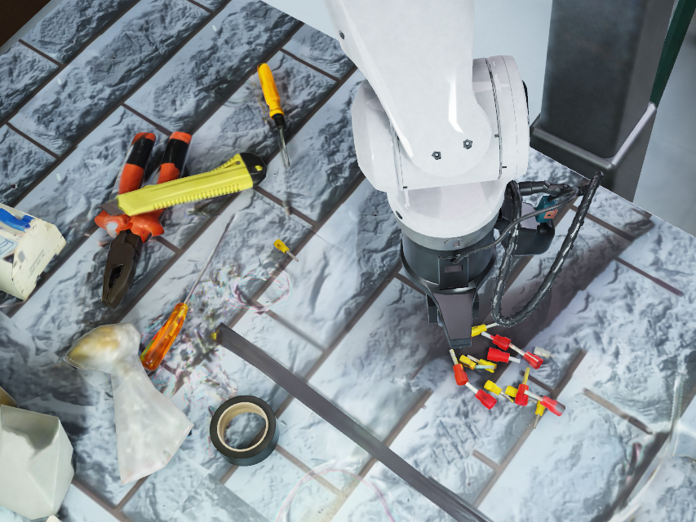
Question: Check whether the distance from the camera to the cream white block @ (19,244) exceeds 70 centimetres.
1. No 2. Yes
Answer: 2.

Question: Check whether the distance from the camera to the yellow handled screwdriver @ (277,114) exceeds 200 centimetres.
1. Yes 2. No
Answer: 2.

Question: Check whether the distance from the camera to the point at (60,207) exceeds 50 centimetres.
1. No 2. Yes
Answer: 2.

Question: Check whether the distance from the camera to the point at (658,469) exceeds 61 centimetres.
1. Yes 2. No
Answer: 1.

